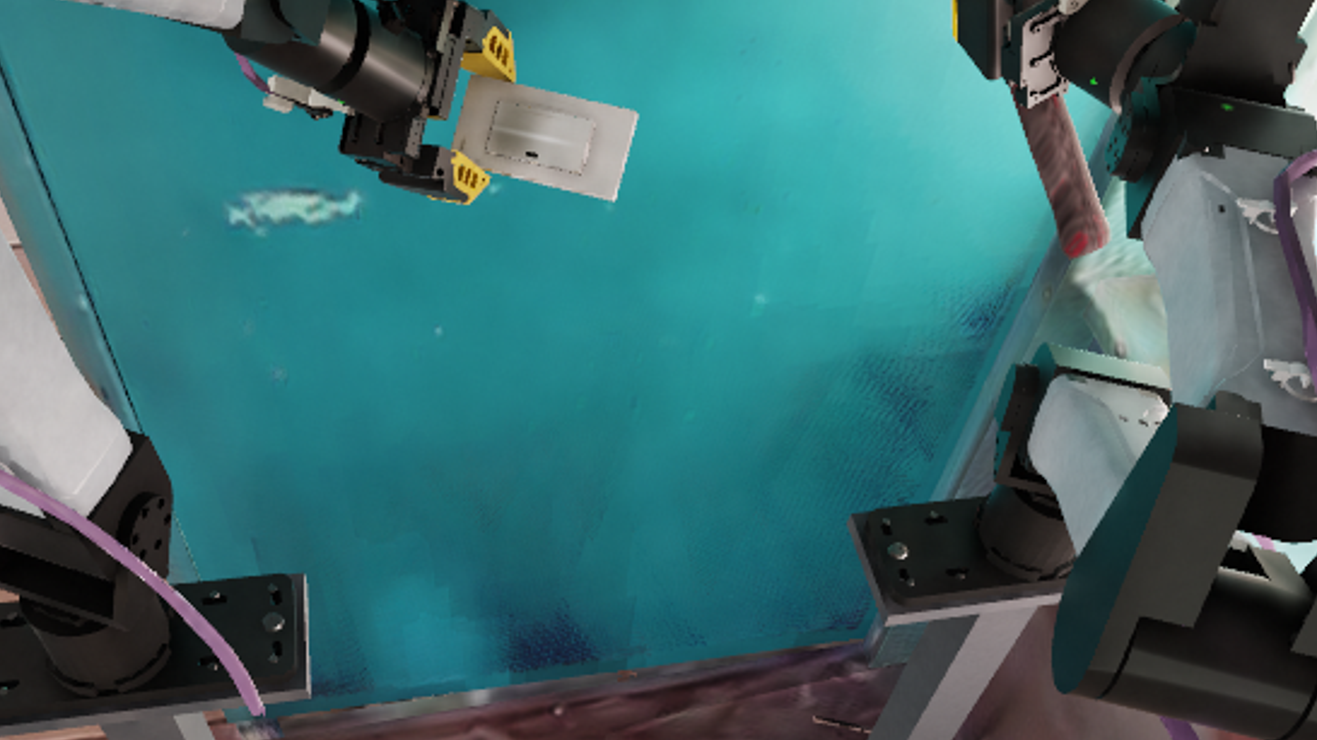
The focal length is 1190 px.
> What's the white rectangular panel's width?
60 millimeters, roughly.
> Can you tell how far the white rectangular panel is from the camera?
About 780 millimeters.
> Longest side of the white rectangular panel — how long?
117 millimeters end to end.
